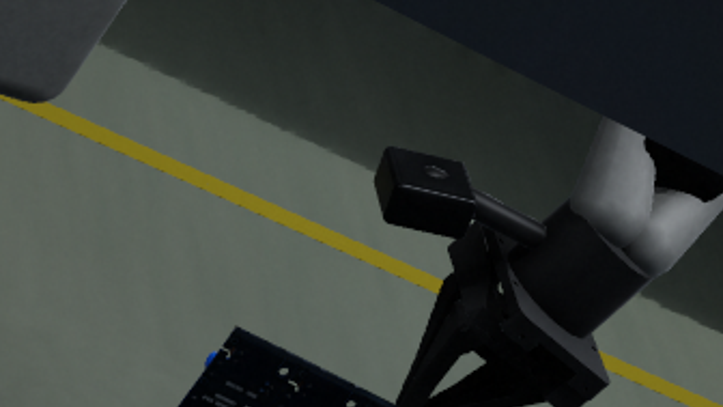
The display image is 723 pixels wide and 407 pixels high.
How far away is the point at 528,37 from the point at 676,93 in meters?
0.05

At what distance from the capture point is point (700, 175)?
1241mm

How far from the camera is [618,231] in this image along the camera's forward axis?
48.30 inches

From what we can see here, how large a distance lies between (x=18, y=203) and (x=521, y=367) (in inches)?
77.26

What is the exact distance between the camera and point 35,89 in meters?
1.44

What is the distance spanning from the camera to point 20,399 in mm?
2840

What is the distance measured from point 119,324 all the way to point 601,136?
1892mm

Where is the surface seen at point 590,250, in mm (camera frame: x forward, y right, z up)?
(1227, 109, -23)

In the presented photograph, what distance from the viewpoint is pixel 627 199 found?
1226 mm

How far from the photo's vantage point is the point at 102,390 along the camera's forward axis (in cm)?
294.8

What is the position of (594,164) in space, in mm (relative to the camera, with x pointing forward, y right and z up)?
(1234, 112, 18)

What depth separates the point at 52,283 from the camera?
3.06 meters

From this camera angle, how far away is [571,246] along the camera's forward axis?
1.23 metres

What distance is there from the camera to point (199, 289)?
3249mm

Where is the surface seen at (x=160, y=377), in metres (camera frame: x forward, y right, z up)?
(3.041, -0.238, -0.206)

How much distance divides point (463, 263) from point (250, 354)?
115 millimetres
